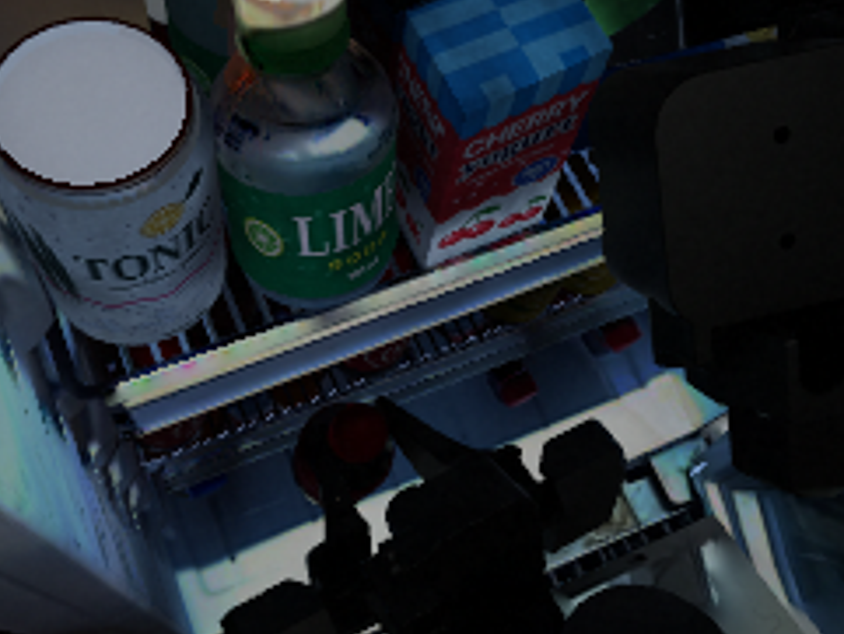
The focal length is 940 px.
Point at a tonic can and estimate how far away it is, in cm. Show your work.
Pixel: (113, 159)
Edges: (15, 227), (213, 128)
Span in the image = sqrt((213 - 15)^2 + (227 - 128)^2) = 221 px
Physical span: about 5.8 cm
Distance = focal length * physical span / span in the image = 940 * 5.8 / 221 = 24.7 cm
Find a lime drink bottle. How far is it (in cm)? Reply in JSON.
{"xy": [302, 246], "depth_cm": 28.5}
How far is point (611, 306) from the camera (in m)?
0.61
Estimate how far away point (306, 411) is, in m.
0.57
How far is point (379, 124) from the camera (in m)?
0.26
